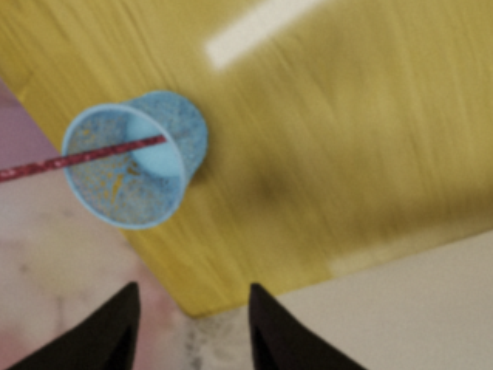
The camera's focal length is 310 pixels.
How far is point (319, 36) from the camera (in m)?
0.24
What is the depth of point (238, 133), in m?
0.28
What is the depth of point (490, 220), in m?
0.28
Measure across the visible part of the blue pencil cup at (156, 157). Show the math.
Physical size ~ 12.4 cm
Edge pixels: (66, 180), (208, 145)
Size in the image = sqrt((208 - 66)**2 + (180 - 145)**2) = 146 px
